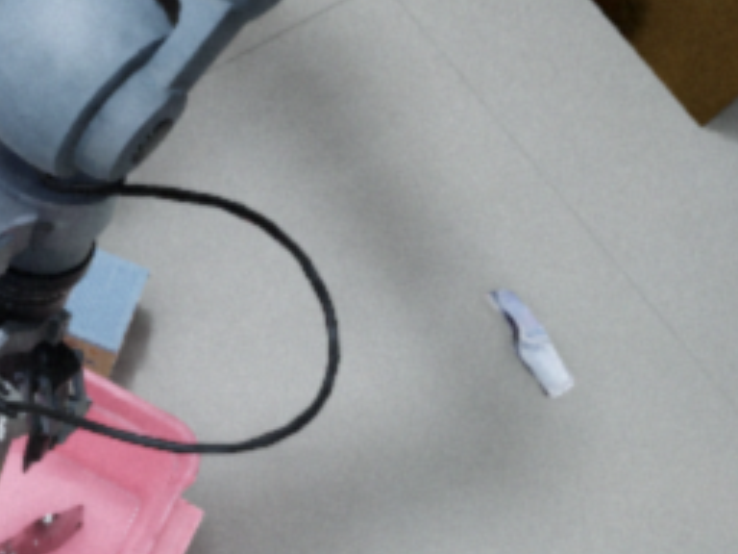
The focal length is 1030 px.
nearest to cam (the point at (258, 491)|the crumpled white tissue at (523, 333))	The point at (258, 491).
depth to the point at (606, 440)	1084 mm.
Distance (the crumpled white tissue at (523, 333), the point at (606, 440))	138 mm.
